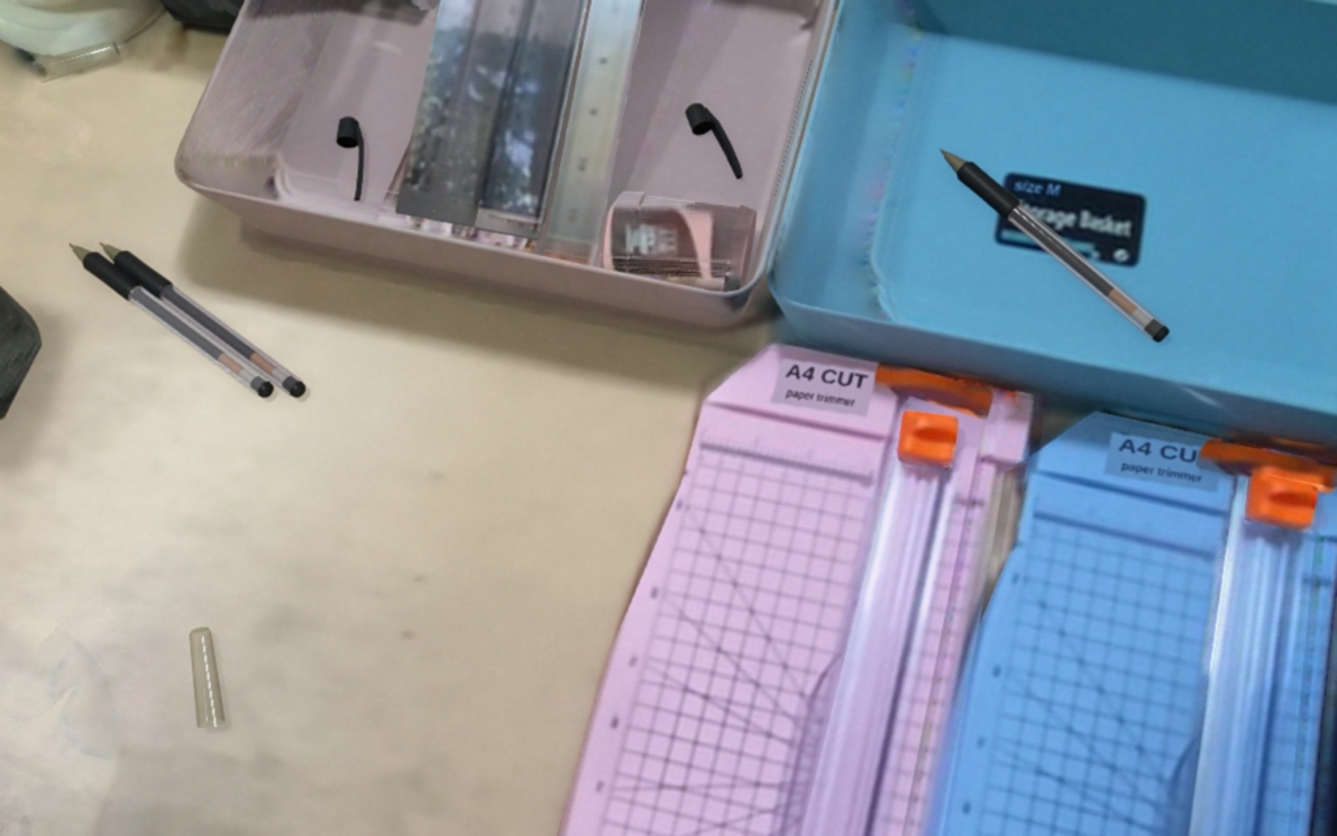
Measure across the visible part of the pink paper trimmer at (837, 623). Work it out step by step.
Real size: about 15.6 cm
Edge pixels: (641, 579), (973, 655)
Size in the image = sqrt((973 - 641)^2 + (655 - 579)^2) = 341 px
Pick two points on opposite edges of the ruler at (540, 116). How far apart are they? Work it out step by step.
Real size: about 3.3 cm
Edge pixels: (502, 108), (563, 121)
Size in the image = sqrt((563 - 502)^2 + (121 - 108)^2) = 62 px
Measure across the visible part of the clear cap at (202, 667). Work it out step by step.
Real size: about 4.7 cm
Edge pixels: (197, 628), (211, 727)
Size in the image = sqrt((211 - 197)^2 + (727 - 628)^2) = 100 px
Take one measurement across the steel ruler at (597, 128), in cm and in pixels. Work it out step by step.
Real size: about 2.8 cm
Edge pixels: (568, 123), (620, 133)
Size in the image = sqrt((620 - 568)^2 + (133 - 123)^2) = 53 px
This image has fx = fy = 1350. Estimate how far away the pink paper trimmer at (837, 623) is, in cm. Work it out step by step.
Depth = focal length * real size / size in the image = 1350 * 15.6 / 341 = 61.8 cm
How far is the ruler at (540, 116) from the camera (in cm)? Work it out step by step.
Depth = focal length * real size / size in the image = 1350 * 3.3 / 62 = 71.9 cm
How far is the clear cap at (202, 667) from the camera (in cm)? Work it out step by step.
Depth = focal length * real size / size in the image = 1350 * 4.7 / 100 = 63.5 cm
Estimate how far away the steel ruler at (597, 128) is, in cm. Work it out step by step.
Depth = focal length * real size / size in the image = 1350 * 2.8 / 53 = 71.3 cm
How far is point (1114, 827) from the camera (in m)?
0.586
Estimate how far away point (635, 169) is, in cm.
72.4
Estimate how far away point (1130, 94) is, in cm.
71.7
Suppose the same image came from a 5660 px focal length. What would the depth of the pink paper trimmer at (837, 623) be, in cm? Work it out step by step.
Depth = focal length * real size / size in the image = 5660 * 15.6 / 341 = 258.9 cm
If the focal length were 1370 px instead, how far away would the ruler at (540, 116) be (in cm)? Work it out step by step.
Depth = focal length * real size / size in the image = 1370 * 3.3 / 62 = 72.9 cm
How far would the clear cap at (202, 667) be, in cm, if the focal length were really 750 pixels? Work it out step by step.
Depth = focal length * real size / size in the image = 750 * 4.7 / 100 = 35.2 cm
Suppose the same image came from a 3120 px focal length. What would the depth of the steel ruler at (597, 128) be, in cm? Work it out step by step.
Depth = focal length * real size / size in the image = 3120 * 2.8 / 53 = 164.8 cm
